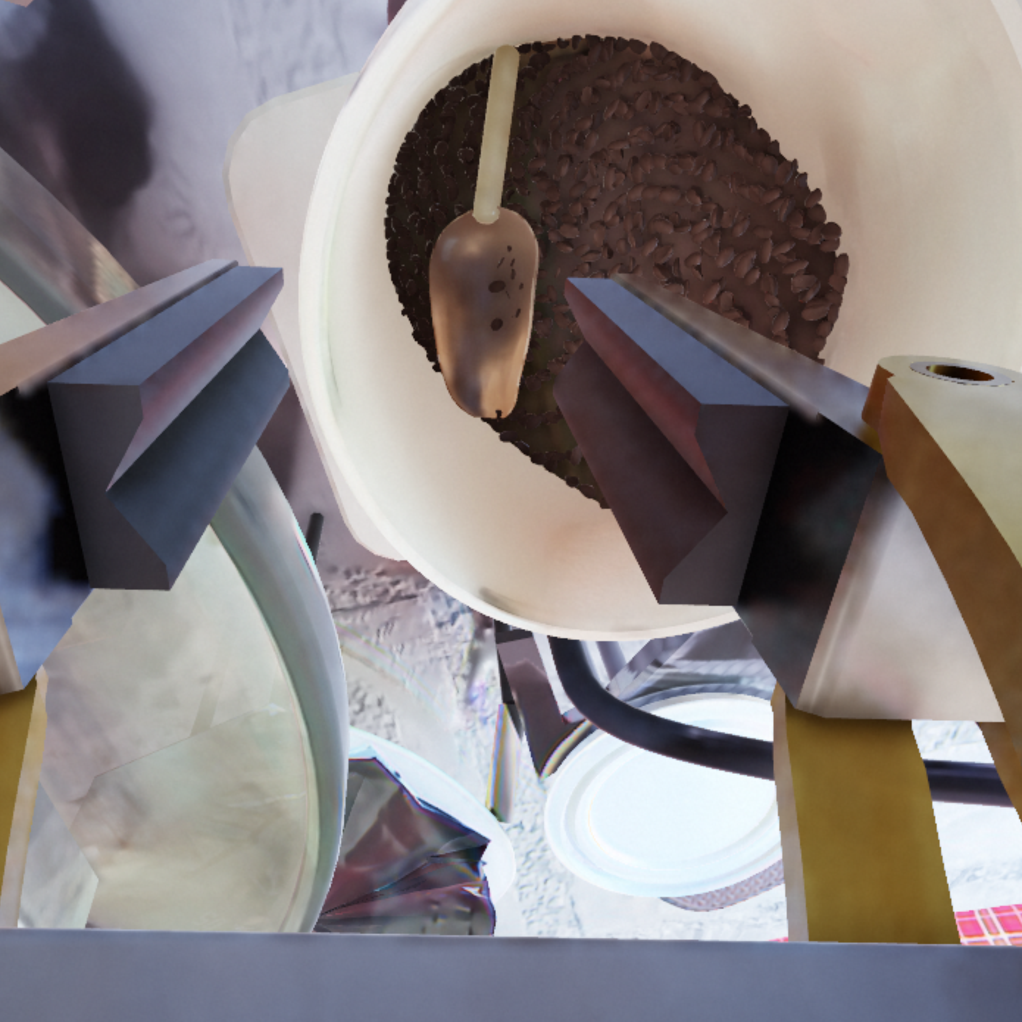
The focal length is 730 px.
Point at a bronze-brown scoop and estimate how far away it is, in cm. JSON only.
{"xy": [459, 322], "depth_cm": 41.5}
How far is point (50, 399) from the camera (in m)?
0.060
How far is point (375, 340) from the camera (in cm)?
34.2
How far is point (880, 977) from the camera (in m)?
0.017
